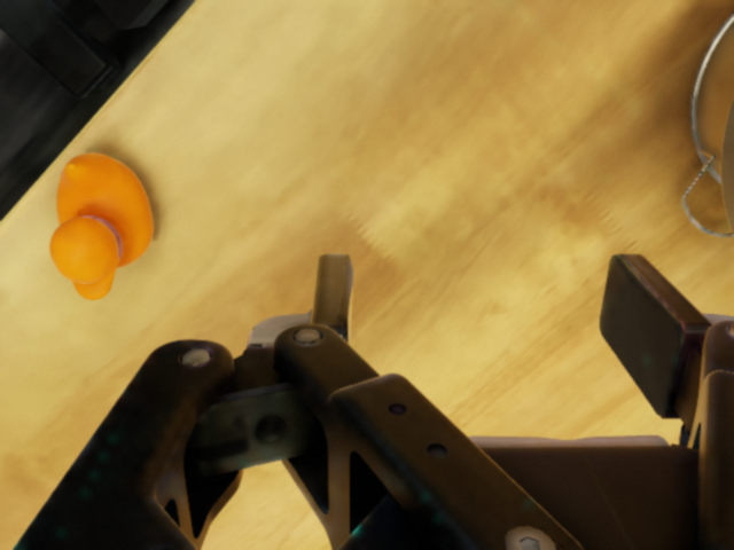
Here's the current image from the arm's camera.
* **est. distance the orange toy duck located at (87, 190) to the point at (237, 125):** 0.064 m
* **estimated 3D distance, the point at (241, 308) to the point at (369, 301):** 0.058 m
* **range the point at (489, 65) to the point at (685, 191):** 0.097 m
